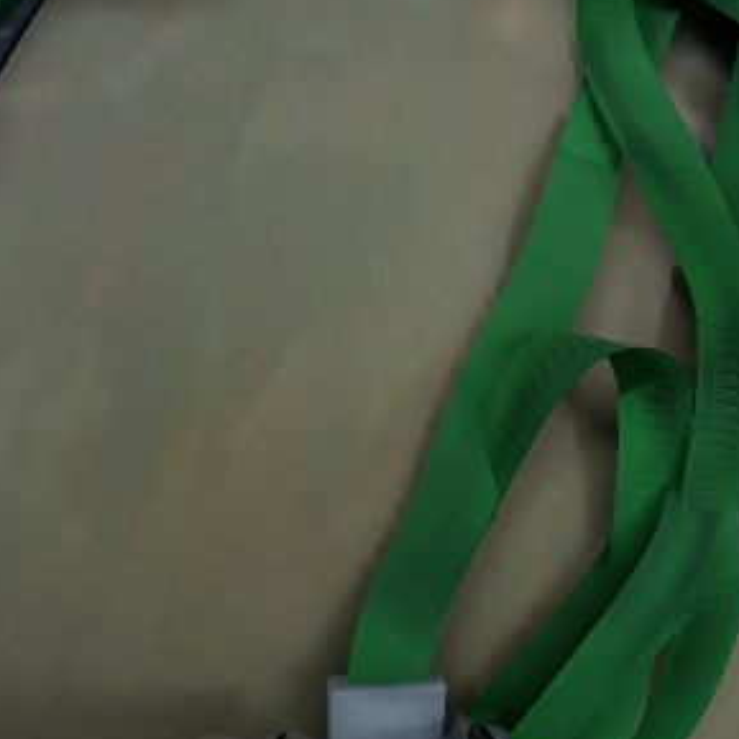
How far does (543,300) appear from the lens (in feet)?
0.356

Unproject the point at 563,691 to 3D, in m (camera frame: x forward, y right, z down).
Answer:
(0.101, 0.038, 0.061)

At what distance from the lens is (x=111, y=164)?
10.5cm

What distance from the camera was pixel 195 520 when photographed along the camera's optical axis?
0.353 feet

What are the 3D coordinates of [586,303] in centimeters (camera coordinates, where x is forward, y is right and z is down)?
(11.5, 4.3, -1.2)

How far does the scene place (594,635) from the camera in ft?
0.335

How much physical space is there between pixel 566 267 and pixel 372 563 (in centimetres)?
6.6

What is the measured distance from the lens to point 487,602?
11.4 centimetres

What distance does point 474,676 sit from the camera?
0.114 meters

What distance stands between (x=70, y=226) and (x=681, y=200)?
0.118m

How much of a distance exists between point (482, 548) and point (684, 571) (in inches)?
1.60

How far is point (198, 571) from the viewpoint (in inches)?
4.24

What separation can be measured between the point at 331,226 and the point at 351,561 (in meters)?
0.062

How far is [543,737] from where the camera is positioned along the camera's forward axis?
0.332ft

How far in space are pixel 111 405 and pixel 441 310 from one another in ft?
0.209

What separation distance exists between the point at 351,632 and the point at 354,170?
0.088 meters

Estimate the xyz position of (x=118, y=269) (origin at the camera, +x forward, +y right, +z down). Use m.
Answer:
(0.105, -0.046, -0.018)

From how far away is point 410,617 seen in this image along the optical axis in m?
0.105
